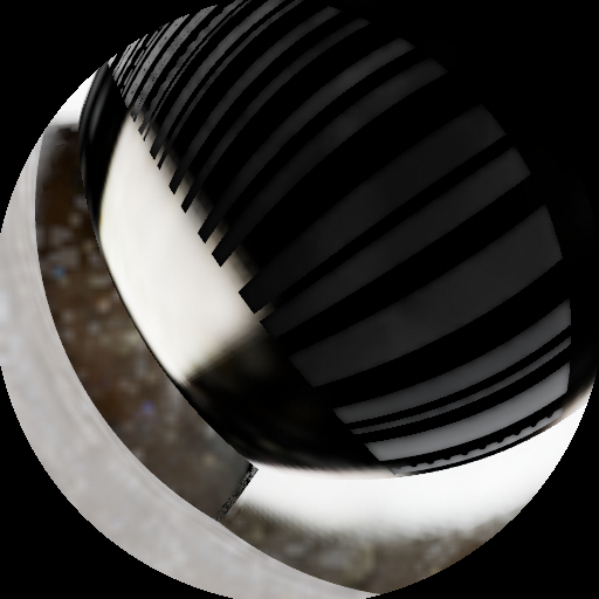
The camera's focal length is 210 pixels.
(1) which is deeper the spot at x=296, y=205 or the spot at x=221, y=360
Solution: the spot at x=221, y=360
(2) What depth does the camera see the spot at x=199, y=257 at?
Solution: 447 mm
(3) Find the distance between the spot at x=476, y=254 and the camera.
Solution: 220 mm
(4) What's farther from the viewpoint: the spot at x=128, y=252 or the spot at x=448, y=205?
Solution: the spot at x=128, y=252
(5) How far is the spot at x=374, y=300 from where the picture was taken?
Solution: 316 mm
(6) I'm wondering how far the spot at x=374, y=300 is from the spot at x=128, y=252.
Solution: 876 mm
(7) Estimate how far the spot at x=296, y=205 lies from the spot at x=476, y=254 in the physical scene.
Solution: 284 mm
